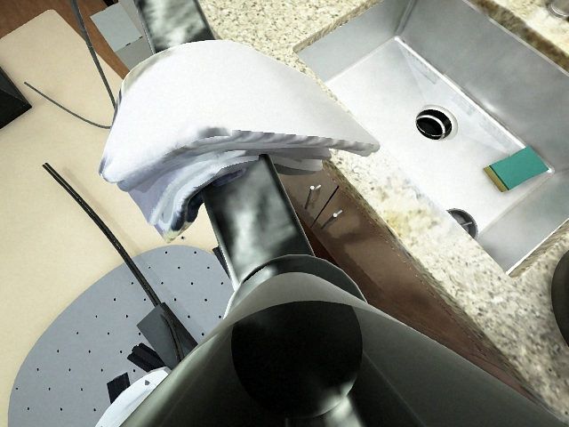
In camera coordinates, the white cloth near 229,99 has a depth of 49 mm.
Looking at the spot at pixel 562,277 and the green sponge near 514,170, the one further back is the green sponge near 514,170.
The brown cabinet door near 398,281 appears at a camera distance of 483 mm.
Looking through the camera, the spot at pixel 430,215 is about 307 mm away.
The estimated distance from the green sponge near 514,170 to the spot at pixel 446,146 is 144 mm.
